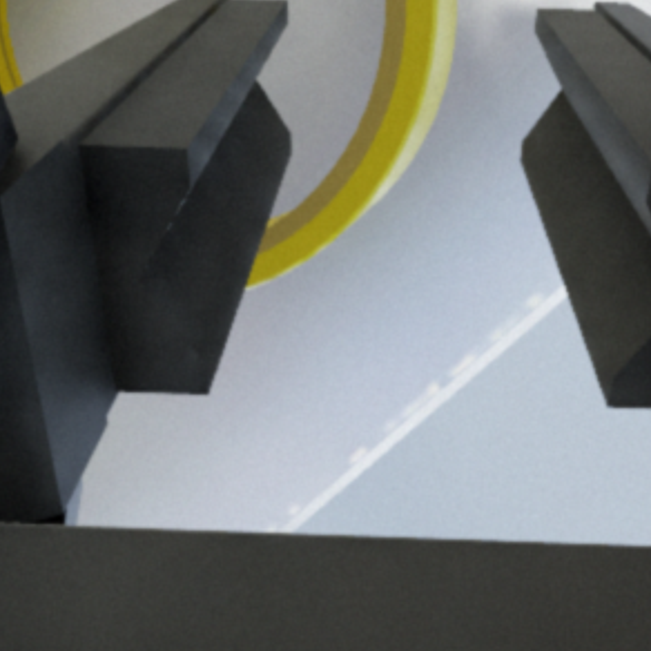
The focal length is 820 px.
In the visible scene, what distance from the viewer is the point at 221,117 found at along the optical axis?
67 mm

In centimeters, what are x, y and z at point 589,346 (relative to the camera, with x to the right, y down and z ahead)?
(2.4, 0.2, 7.1)

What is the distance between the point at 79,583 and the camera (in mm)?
24

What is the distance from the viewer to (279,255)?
0.442 feet

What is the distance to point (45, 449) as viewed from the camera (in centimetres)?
5.6

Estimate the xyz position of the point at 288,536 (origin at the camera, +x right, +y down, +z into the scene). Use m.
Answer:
(-0.001, 0.006, 0.025)

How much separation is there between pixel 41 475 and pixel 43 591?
0.035m

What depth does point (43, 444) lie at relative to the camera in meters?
0.056

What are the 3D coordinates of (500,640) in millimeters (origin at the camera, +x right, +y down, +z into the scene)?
(5, 8, 22)

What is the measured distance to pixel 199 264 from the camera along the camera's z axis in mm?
72

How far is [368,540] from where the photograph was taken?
25 millimetres

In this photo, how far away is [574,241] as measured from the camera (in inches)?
3.20

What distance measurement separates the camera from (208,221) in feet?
0.254

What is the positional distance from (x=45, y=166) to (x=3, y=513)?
0.024 m
